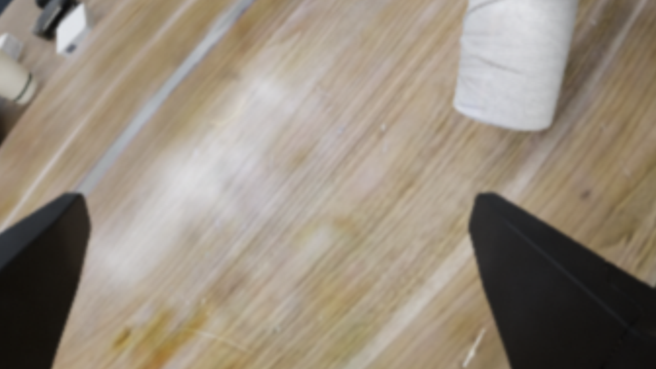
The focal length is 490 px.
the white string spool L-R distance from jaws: Right 102 mm
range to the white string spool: 179 mm
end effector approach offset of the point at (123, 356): 169 mm
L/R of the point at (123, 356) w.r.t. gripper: Left
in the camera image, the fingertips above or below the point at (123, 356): Above
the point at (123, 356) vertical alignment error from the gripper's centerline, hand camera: Down 288 mm
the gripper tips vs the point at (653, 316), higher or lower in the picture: Higher
